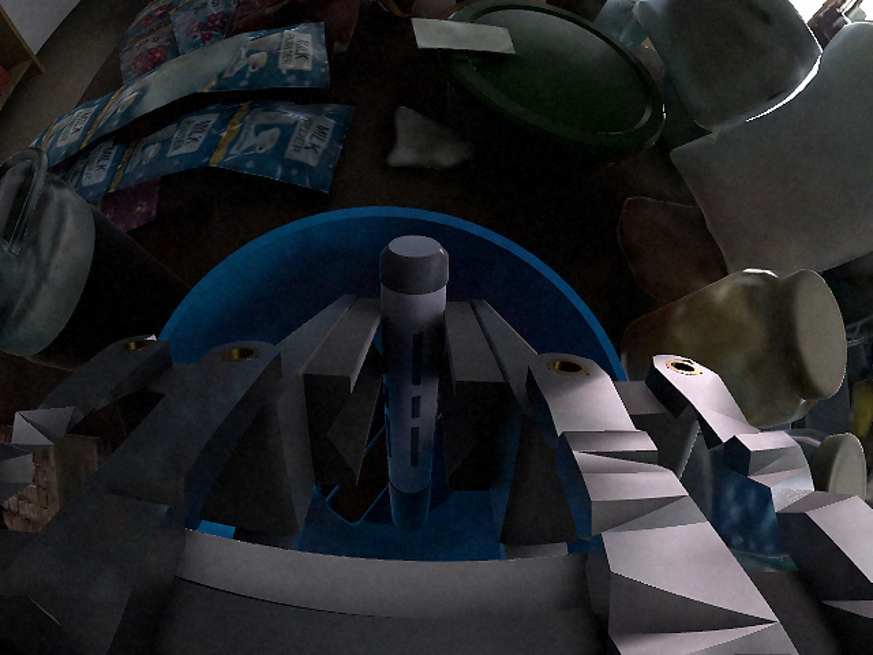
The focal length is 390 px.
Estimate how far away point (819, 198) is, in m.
0.16
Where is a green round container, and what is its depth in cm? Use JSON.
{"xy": [566, 100], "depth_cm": 24.3}
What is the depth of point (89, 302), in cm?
10.7
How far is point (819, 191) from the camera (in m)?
0.15
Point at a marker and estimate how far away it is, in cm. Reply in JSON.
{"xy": [411, 400], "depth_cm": 11.1}
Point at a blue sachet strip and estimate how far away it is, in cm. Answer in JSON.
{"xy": [209, 63], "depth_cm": 21.3}
